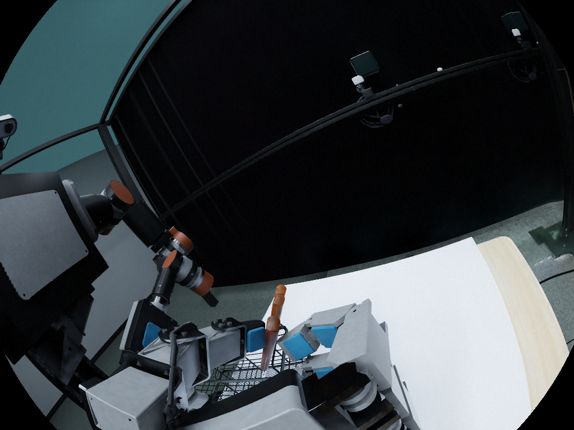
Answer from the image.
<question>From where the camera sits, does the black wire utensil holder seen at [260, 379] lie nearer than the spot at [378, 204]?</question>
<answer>Yes.</answer>
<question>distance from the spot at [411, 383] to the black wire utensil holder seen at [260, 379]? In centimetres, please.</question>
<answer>20.0 cm.</answer>
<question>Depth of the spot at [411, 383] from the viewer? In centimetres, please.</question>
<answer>19.5 cm.</answer>
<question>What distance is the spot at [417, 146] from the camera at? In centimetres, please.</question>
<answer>89.1 cm.</answer>
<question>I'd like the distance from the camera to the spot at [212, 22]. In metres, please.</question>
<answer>0.865 m.</answer>
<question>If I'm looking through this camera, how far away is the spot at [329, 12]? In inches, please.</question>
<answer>27.7 in.</answer>
